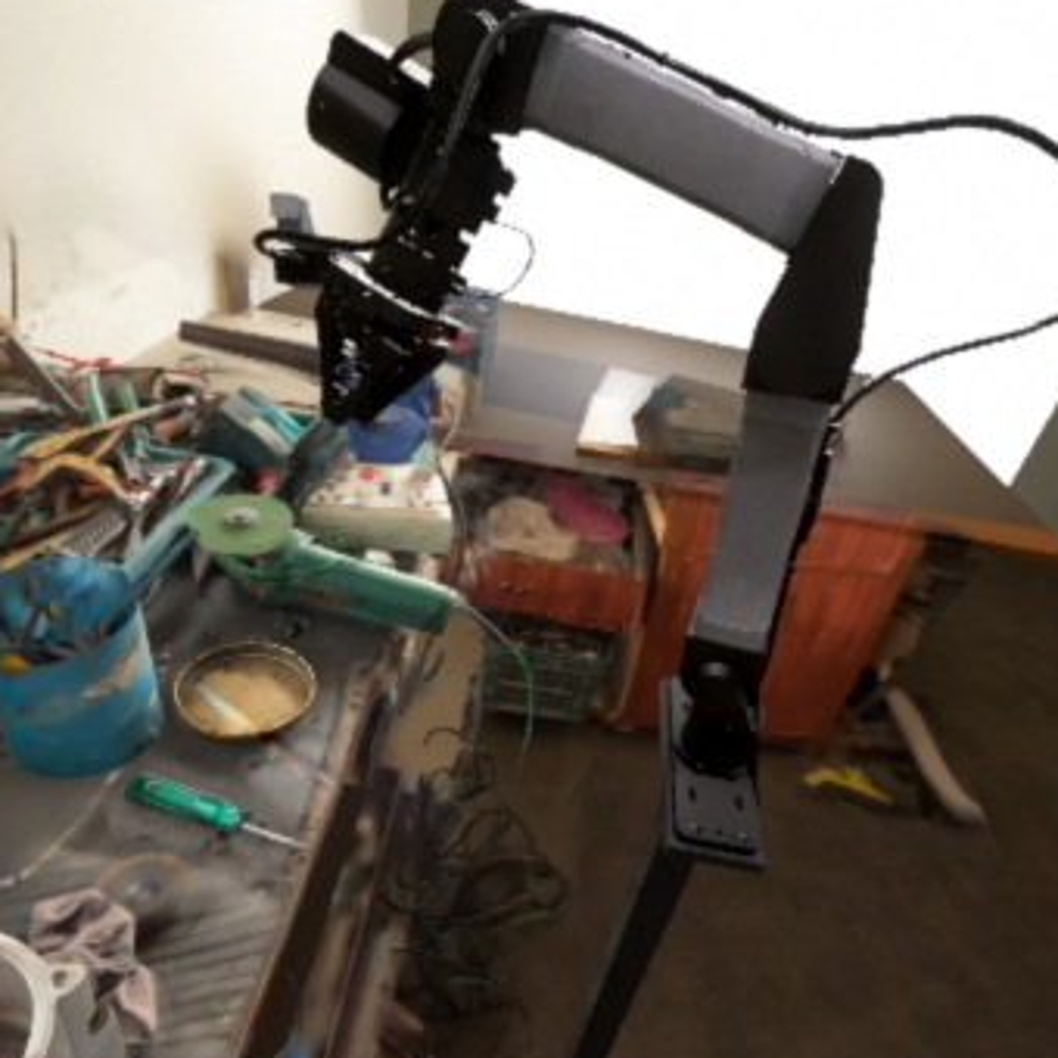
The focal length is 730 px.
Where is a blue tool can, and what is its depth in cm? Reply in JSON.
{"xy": [23, 627], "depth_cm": 57.0}
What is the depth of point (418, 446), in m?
0.990
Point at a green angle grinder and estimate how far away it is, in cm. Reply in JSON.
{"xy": [231, 527], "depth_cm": 71.2}
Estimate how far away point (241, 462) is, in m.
0.908
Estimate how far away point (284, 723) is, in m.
0.619
